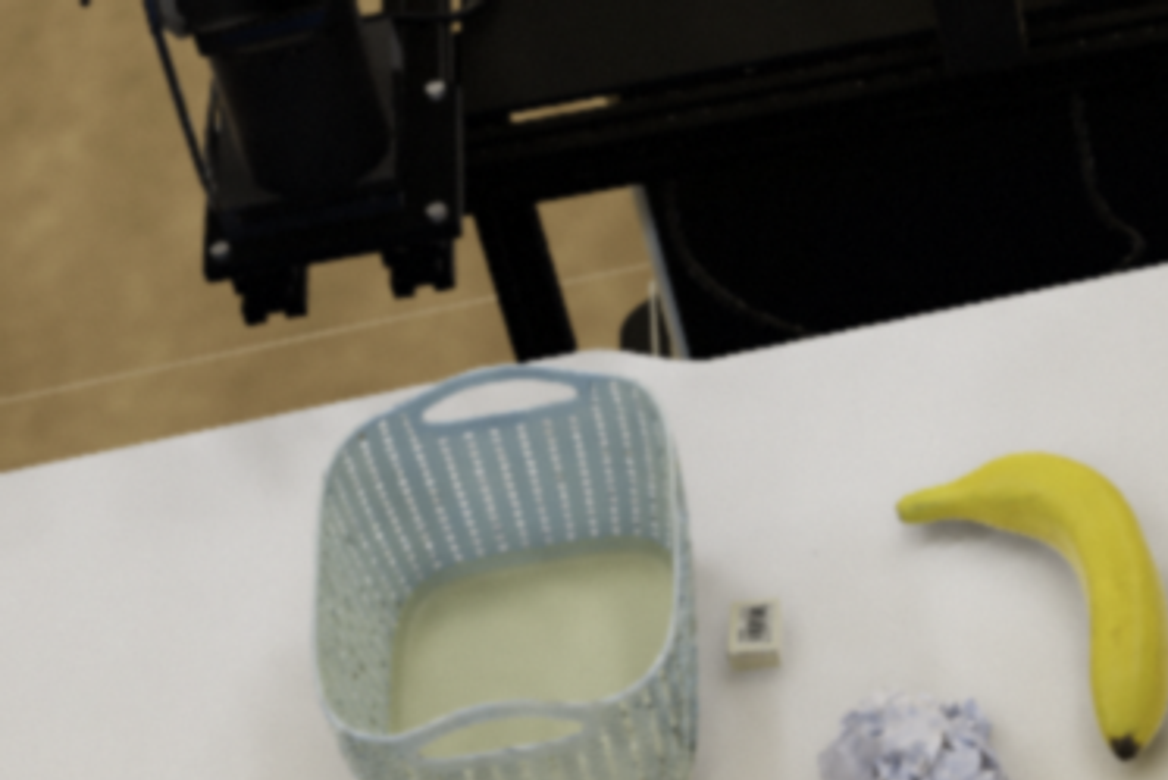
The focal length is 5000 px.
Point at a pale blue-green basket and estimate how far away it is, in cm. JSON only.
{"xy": [602, 646], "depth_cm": 215.9}
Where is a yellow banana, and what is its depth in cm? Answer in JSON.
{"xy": [1016, 499], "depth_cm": 214.6}
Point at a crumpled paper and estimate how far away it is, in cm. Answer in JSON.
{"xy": [909, 759], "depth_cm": 202.7}
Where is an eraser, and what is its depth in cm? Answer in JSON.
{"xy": [746, 653], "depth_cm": 213.0}
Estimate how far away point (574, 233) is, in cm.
357.4
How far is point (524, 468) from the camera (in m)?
2.183
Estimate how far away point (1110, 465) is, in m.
2.195
